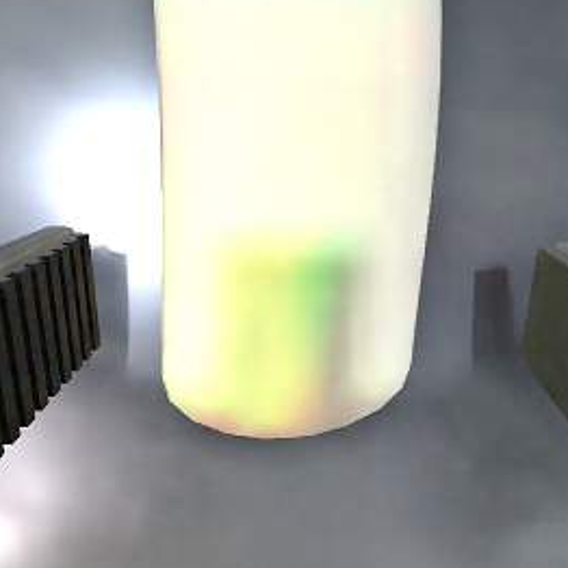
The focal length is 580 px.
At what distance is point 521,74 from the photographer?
0.131m

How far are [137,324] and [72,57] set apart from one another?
0.180ft

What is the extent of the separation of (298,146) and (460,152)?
3.8 centimetres

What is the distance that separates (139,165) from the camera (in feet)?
0.404

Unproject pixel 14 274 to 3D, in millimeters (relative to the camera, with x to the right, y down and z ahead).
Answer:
(-34, -1, 76)

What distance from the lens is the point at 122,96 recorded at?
12.2 cm

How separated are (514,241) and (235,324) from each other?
0.220ft

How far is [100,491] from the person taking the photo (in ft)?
0.409

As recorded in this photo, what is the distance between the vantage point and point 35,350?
0.080 metres

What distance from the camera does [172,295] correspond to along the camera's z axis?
0.119 metres

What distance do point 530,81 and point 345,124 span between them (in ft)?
0.152

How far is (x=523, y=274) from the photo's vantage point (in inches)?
5.25

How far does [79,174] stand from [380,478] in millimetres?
93

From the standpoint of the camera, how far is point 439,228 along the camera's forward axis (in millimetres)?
131

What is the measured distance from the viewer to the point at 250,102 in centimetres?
11.7

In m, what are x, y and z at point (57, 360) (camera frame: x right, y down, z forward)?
(-0.033, 0.012, 0.087)

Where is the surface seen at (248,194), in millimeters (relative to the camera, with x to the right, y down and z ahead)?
(-7, -18, 118)
